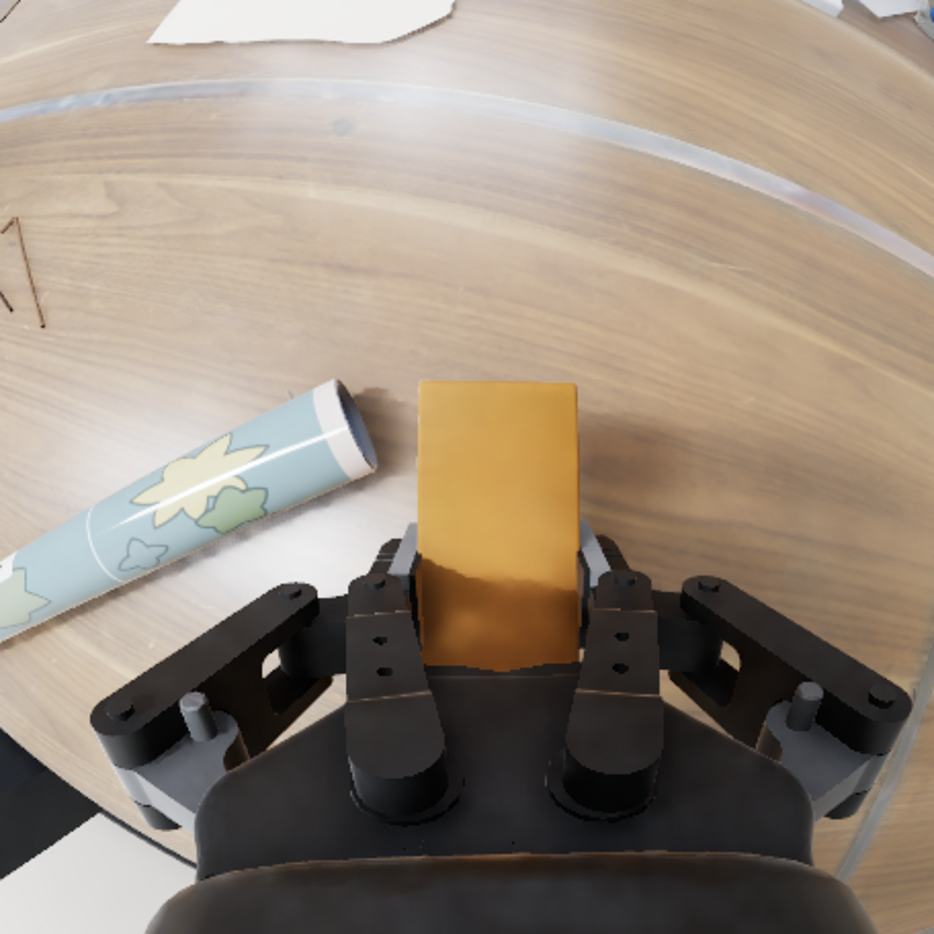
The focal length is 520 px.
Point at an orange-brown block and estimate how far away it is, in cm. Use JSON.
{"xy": [527, 549], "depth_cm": 12.9}
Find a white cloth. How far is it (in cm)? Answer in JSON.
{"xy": [326, 11], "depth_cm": 26.7}
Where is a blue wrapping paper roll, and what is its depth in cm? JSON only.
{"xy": [201, 511], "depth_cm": 19.2}
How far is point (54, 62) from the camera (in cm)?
28.3
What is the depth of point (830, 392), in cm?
23.4
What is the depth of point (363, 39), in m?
0.262
